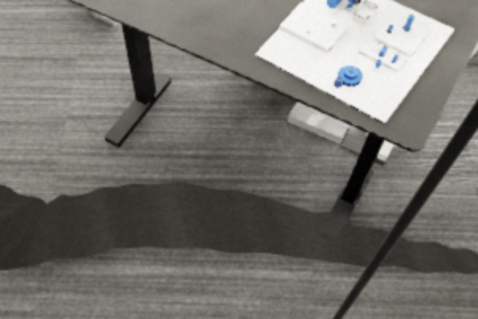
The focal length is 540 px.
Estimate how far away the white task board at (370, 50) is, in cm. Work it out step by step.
True size ≈ 37.9 cm
Opposite edges: (294, 10), (419, 77)
Size in the image = √((419 − 294)² + (77 − 10)²) = 142 px
Distance from the camera = focal length × true size / size in the image = 540 × 37.9 / 142 = 144.1 cm
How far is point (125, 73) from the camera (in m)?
2.40
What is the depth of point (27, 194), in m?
2.14
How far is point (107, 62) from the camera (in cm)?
242.8
